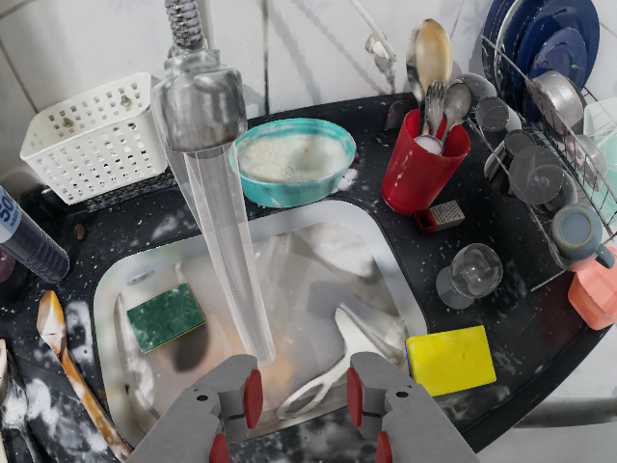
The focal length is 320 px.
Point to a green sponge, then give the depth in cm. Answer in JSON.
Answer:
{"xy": [147, 323], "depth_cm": 39.8}

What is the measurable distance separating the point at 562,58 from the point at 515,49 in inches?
3.95

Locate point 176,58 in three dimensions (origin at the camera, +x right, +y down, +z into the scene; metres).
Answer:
(-0.059, -0.078, 0.121)

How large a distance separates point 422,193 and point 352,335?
8.10 inches

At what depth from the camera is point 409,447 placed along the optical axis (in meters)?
0.095

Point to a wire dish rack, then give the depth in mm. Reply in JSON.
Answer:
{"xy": [609, 231], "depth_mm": 344}

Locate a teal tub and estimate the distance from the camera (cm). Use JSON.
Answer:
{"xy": [270, 155], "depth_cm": 43.3}

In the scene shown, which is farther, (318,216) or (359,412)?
(318,216)

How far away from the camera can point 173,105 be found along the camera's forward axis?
126 millimetres

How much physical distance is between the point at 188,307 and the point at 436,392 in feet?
1.107

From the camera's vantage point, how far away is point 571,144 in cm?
34.4

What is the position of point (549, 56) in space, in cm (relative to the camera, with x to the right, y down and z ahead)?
(37.1, -27.0, 34.4)

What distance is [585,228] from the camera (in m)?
0.283

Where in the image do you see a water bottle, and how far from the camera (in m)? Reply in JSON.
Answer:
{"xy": [34, 257], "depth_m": 0.294}

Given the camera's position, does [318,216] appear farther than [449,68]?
Yes

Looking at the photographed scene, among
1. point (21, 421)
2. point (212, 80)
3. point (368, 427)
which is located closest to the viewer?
point (212, 80)

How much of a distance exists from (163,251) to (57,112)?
242 millimetres

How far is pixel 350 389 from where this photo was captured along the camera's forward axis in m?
0.168

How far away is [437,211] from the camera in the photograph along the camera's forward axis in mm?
434

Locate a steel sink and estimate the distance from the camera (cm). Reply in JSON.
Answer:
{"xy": [193, 246], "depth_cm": 43.9}

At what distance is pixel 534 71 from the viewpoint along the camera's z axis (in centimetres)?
34.2

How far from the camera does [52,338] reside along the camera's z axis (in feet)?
1.022

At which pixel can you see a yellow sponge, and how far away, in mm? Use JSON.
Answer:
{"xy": [445, 366], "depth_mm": 327}
